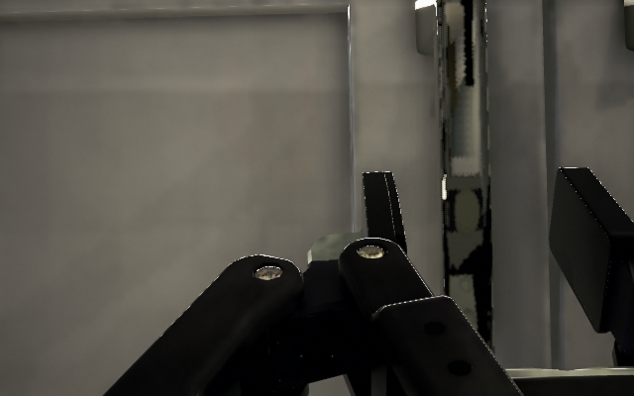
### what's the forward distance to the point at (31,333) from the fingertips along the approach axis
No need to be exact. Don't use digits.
two centimetres

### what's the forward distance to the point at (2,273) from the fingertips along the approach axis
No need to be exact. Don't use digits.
three centimetres

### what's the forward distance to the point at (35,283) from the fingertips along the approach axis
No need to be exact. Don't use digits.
three centimetres

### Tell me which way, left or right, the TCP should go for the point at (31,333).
left

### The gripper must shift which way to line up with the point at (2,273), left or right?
left

